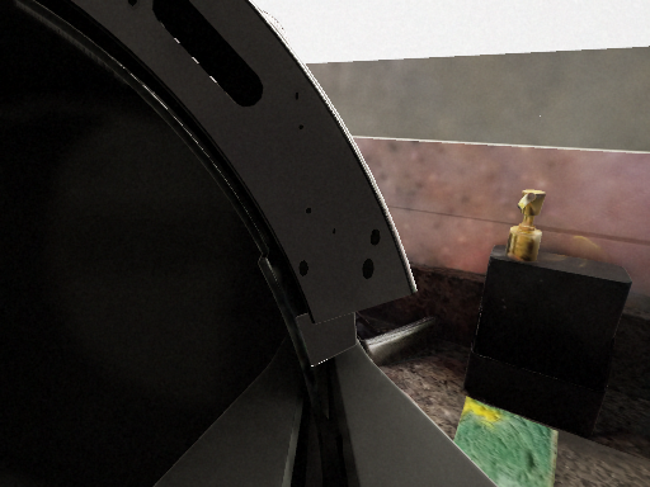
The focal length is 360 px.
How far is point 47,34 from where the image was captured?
0.104m

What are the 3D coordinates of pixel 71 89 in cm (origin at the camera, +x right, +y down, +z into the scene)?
(-10.9, -6.6, 15.7)

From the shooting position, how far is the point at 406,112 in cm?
47.2

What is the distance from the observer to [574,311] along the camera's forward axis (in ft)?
1.099

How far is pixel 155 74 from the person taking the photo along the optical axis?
0.063 metres

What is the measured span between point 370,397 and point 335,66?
0.516 meters

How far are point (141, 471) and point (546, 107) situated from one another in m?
0.479

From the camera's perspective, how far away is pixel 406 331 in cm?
41.8

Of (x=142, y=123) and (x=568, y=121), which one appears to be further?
(x=568, y=121)

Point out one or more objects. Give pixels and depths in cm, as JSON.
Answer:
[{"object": "black soap dispenser caddy", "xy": [533, 293], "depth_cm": 34.8}]

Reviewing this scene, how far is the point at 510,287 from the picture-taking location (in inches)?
14.06

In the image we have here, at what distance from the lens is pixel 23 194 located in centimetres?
16.9

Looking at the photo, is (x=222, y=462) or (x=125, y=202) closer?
(x=222, y=462)

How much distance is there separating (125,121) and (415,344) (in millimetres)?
379

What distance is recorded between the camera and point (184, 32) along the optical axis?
124mm

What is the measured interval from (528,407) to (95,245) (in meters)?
0.385

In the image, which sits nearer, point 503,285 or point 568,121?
point 503,285

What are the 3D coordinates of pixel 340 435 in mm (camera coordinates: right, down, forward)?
(3, 33, 62)
